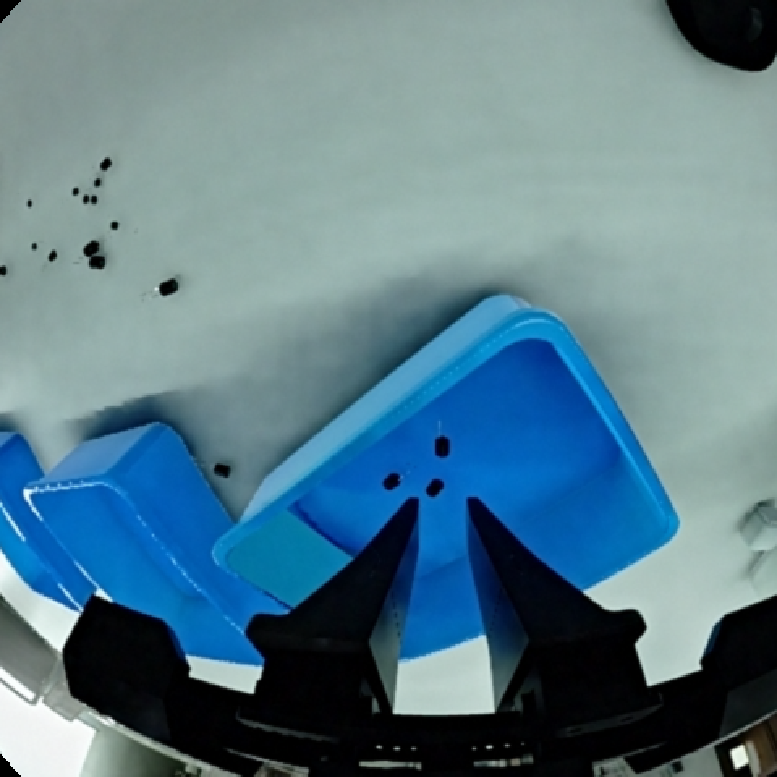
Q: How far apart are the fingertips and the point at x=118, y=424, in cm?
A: Looks like 19.3 cm.
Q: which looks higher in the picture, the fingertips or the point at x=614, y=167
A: In the picture, the point at x=614, y=167 appears higher than the fingertips.
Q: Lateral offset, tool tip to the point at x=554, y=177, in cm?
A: 4.1 cm right, approximately.
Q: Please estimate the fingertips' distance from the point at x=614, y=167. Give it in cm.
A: 14.4 cm.
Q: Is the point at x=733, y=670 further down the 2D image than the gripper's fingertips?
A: Yes.
